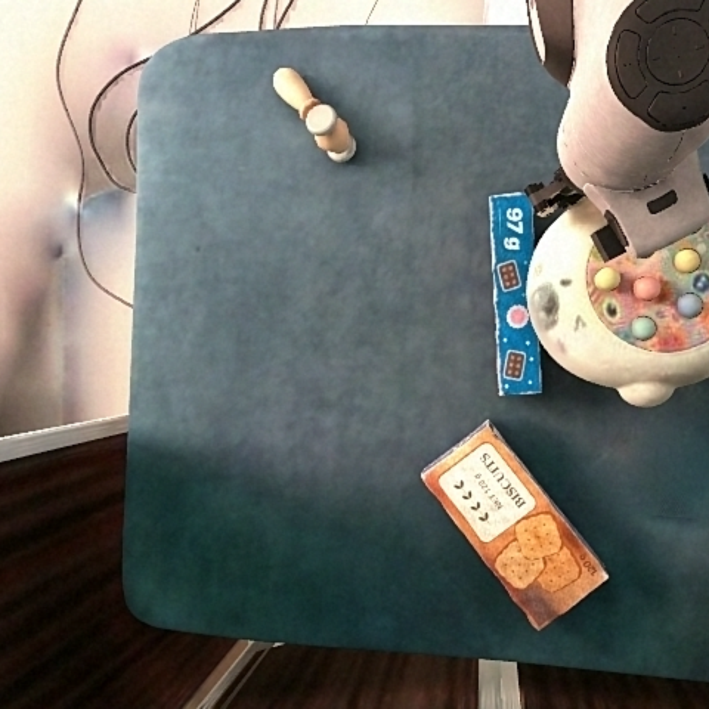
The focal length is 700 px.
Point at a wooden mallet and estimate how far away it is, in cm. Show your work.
Location: (285, 80)
Opposite edges: (281, 68), (349, 157)
Span in the image = sqrt((349 - 281)^2 + (157 - 68)^2) = 112 px
Actual span: about 12.7 cm
Depth = focal length * actual span / span in the image = 700 * 12.7 / 112 = 79.4 cm
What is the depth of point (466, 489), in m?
0.747
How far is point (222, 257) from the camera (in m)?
0.832
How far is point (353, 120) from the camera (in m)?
0.807
